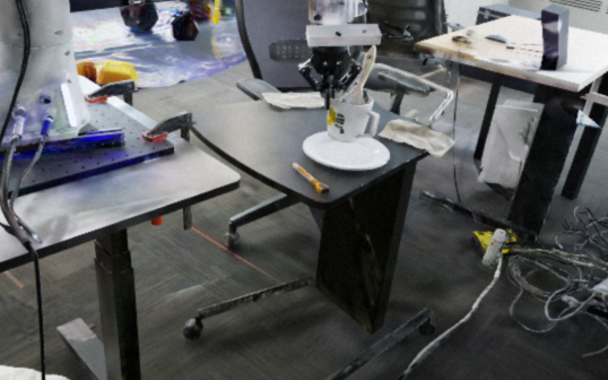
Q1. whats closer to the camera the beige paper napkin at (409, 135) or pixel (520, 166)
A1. beige paper napkin at (409, 135)

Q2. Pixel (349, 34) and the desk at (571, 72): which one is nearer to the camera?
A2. pixel (349, 34)

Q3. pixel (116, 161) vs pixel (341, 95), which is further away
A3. pixel (341, 95)

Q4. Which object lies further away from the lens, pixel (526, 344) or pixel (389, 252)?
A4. pixel (526, 344)

